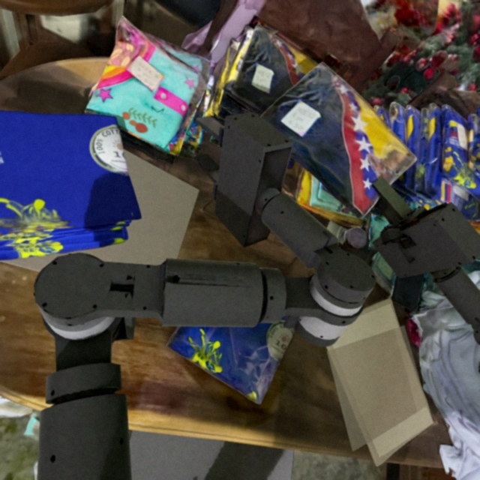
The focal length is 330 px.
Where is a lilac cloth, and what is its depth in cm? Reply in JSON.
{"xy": [244, 19], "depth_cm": 72.1}
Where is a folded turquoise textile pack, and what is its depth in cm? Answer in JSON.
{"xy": [171, 99], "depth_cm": 62.3}
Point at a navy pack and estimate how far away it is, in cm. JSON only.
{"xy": [349, 145], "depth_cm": 55.2}
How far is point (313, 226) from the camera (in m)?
0.37
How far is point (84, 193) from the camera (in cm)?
46.9
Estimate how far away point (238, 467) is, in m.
1.03
